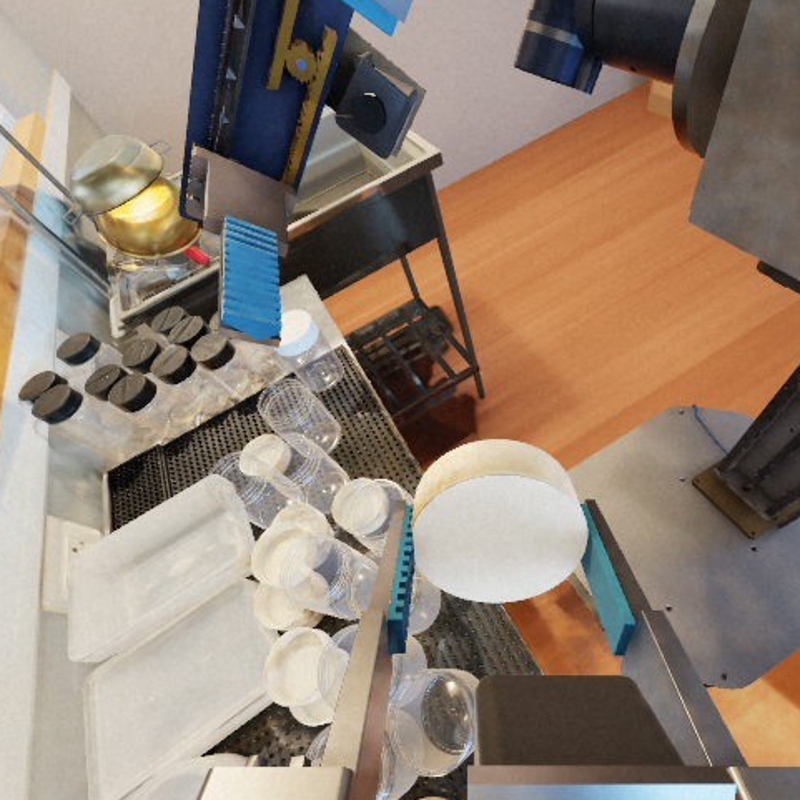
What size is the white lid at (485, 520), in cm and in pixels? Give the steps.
Real span ~ 5.7 cm
Edge pixels: (412, 520), (585, 520)
Apparent span = 585 - 412 = 173 px
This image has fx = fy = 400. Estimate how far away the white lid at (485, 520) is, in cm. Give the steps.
Distance = focal length * real span / apparent span = 400 * 5.7 / 173 = 13.2 cm
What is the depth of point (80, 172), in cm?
74.8
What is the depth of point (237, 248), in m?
0.13
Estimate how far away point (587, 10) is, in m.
0.37
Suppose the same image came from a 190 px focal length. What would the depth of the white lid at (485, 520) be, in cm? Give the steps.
Distance = focal length * real span / apparent span = 190 * 5.7 / 173 = 6.3 cm
